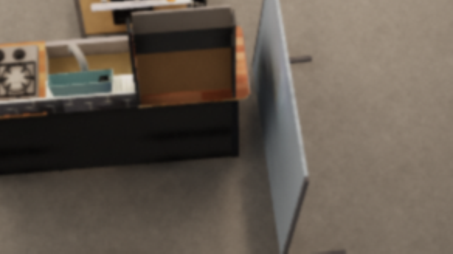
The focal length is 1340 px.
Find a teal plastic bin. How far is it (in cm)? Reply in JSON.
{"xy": [70, 89], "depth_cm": 452.3}
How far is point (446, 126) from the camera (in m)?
5.192
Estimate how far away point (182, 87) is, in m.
4.658
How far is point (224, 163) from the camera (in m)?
5.118
